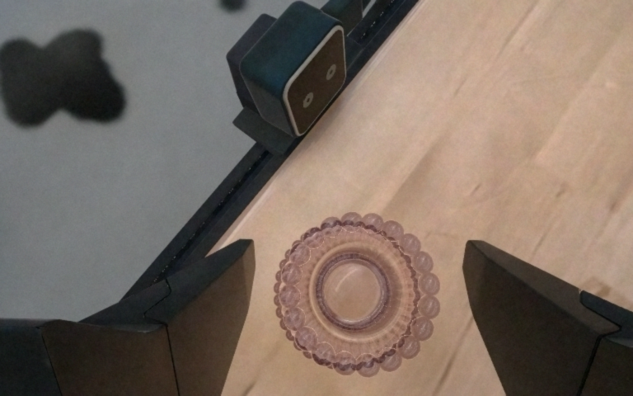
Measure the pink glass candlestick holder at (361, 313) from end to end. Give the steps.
Actual size ≈ 3.8 cm
Edge pixels: (309, 228), (402, 358)
Apparent size = √((402 - 309)² + (358 - 228)²) = 160 px
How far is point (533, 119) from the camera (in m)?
0.199
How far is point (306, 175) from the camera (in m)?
0.197
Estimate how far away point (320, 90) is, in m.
0.177
